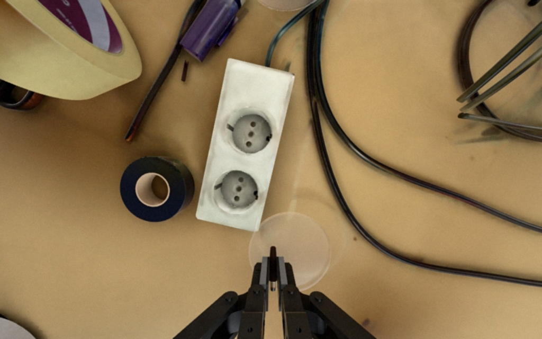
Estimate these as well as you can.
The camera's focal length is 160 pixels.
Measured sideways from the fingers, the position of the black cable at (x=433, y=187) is 7 inches to the right.
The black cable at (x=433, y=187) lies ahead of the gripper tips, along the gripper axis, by 1 inch.
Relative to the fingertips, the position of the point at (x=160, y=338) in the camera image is lower.
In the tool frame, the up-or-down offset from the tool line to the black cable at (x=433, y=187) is 3 inches up.
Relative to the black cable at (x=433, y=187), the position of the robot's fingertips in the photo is lower.
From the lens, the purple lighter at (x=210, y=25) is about 6 inches away.
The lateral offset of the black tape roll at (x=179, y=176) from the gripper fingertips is 4 inches to the left.
